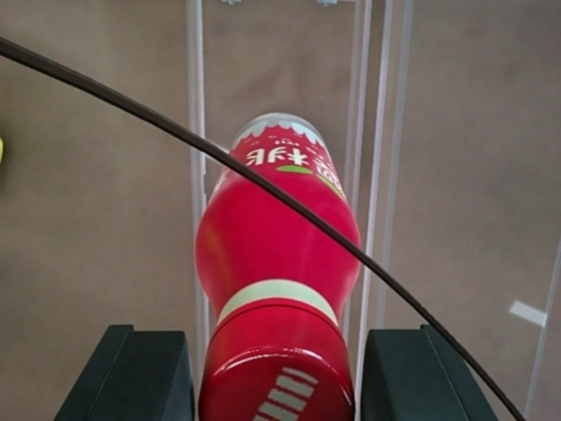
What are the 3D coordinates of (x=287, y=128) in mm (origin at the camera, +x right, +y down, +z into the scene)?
(3, -33, 216)

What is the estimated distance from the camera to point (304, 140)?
20.1cm

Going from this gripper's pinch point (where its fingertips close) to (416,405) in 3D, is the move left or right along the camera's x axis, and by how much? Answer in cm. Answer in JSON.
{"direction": "right", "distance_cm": 2.0}

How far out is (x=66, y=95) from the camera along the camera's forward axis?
260 mm

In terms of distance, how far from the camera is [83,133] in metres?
0.266

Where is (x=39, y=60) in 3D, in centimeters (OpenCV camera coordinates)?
(-1.2, -0.7, 2.6)

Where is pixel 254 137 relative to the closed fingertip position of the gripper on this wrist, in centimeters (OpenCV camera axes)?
(-1.0, -5.8, 10.3)

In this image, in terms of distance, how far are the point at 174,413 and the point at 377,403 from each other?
31mm

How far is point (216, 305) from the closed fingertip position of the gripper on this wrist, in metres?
0.023

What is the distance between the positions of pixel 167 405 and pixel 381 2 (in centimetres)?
21.9

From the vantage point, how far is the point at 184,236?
284 mm

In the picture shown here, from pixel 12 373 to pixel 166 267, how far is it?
0.382ft

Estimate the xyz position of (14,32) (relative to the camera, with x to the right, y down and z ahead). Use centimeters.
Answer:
(-12.6, -8.4, 25.1)

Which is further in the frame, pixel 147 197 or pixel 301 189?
pixel 147 197

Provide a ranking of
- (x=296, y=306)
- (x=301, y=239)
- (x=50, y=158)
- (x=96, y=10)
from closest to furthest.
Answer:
(x=296, y=306), (x=301, y=239), (x=96, y=10), (x=50, y=158)

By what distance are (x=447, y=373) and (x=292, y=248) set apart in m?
0.046

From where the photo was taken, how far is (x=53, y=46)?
0.830ft

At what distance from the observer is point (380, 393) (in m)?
0.082

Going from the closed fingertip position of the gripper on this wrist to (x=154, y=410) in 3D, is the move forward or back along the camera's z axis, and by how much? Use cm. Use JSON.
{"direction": "back", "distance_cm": 2.6}

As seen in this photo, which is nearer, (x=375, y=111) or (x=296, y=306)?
(x=296, y=306)

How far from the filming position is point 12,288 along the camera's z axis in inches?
11.57

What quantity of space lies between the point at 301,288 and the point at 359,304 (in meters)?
0.197

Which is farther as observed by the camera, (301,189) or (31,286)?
(31,286)

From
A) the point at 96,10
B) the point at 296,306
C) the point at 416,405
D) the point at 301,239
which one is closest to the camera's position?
the point at 416,405

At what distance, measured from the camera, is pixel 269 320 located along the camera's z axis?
9.3 cm

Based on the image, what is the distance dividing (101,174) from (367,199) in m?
0.139

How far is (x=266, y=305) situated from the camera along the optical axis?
9.8 cm
